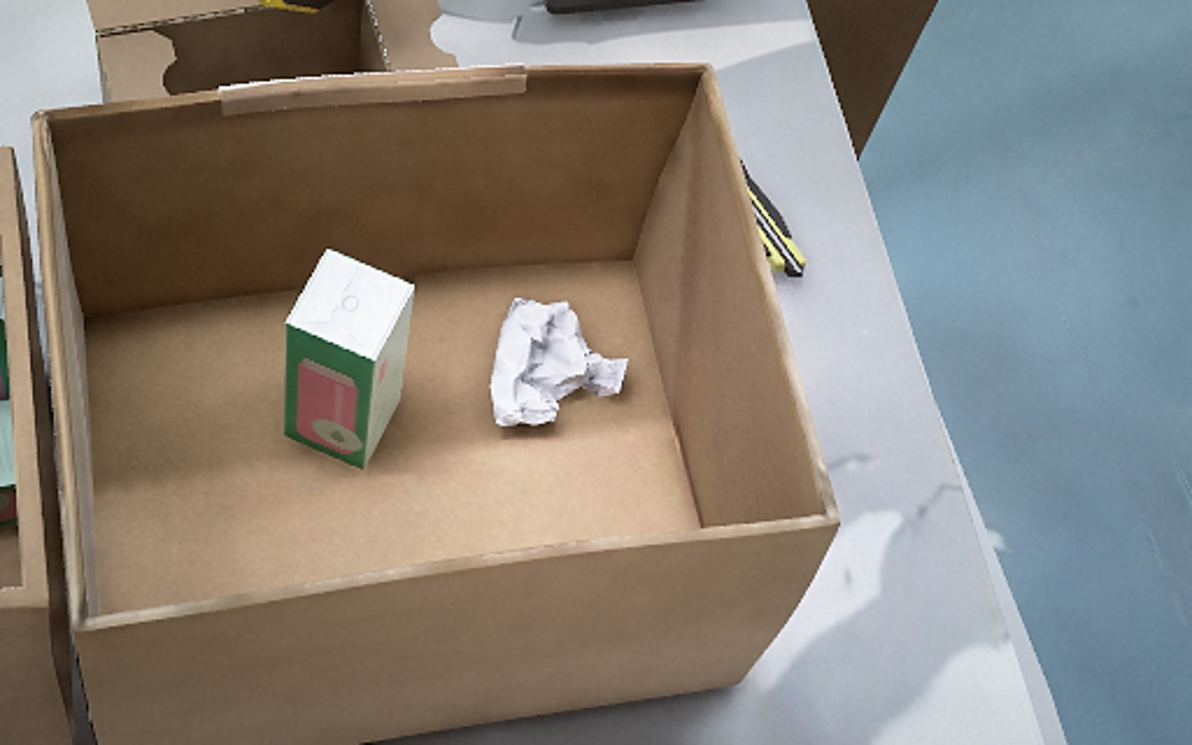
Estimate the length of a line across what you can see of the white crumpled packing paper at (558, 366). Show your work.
Actual size ≈ 10.0 cm
Opposite edges: (496, 360), (623, 373)
Apparent size = √((623 - 496)² + (373 - 360)²) = 128 px
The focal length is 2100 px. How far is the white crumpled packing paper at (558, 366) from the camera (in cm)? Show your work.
Distance = focal length × actual size / apparent size = 2100 × 10.0 / 128 = 164.1 cm
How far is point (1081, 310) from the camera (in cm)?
265.8
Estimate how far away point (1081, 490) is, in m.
2.537
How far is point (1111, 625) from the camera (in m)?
2.458
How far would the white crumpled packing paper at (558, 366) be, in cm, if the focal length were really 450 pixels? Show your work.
Distance = focal length × actual size / apparent size = 450 × 10.0 / 128 = 35.2 cm
